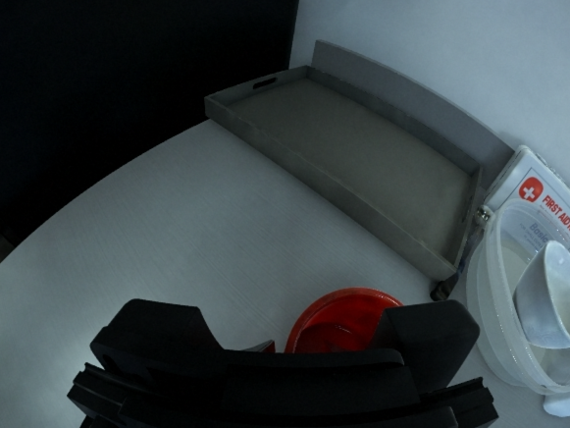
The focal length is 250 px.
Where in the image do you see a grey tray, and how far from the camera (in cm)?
(331, 146), 35.2 cm

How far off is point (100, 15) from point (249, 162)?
0.965 ft

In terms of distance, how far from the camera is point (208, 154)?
322 millimetres

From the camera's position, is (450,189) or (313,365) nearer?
(313,365)

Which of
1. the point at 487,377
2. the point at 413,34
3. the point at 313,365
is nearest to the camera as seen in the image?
the point at 313,365

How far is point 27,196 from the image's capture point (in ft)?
0.763

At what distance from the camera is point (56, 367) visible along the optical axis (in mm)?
136

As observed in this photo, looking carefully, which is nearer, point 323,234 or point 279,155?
point 323,234

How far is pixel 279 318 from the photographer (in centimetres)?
20.8

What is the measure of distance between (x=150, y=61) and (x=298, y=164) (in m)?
0.273

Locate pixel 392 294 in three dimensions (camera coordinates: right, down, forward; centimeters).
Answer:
(11.0, 8.2, 23.1)

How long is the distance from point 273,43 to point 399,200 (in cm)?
40.4

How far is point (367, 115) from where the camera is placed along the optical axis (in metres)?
0.428

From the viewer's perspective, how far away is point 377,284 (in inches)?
9.31

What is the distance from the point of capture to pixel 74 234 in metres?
0.224

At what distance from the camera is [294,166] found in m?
0.299

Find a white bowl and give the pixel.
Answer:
[545,294]

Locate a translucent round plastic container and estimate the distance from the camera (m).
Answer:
(481, 292), 0.196 m

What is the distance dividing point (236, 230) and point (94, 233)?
17.2 cm

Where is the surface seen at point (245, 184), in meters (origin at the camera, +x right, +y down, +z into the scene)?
(-0.047, -0.036, 0.297)
